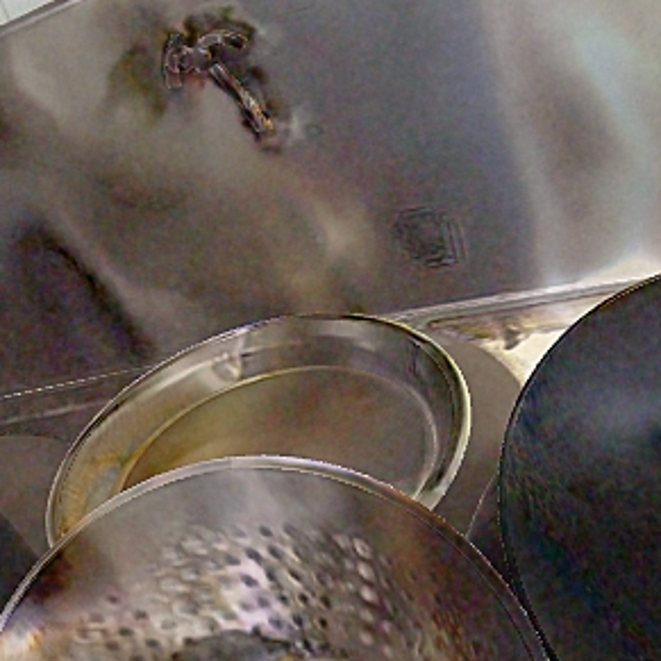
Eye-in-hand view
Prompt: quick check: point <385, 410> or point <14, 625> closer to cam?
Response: point <14, 625>

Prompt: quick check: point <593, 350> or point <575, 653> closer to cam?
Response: point <575, 653>

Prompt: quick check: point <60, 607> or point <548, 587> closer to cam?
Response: point <548, 587>

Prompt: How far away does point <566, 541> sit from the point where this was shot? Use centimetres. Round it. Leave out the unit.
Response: 32

